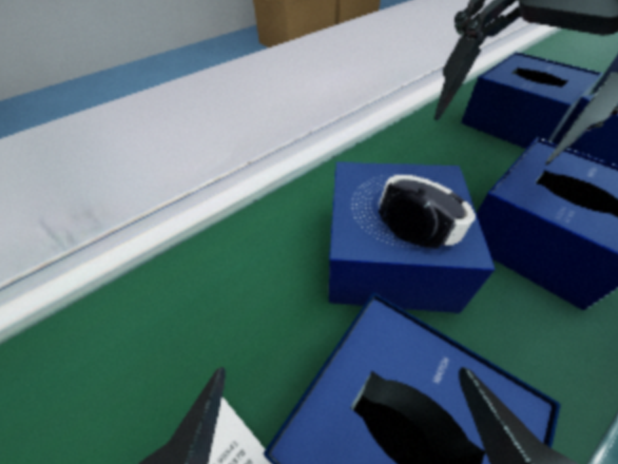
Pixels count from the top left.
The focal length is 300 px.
**Which one's further back, the watch at <442, 213> or the blue box at <535, 206>?**
The blue box.

**Which one's further back, point <173, 329> or point <447, 156>?**
Point <447, 156>.

**Which one's further back, point <436, 392> or point <445, 139>?**
Point <445, 139>.

**Which one's further back, point <213, 350> or point <518, 23>?**
Point <518, 23>.

**Point <432, 259> is how far from the camera, in cm?**
Approx. 23.7 centimeters.

**Say how far the blue box at <535, 206> is from the watch at <442, 213>. In cm, please.**
Approx. 12.5 centimeters.

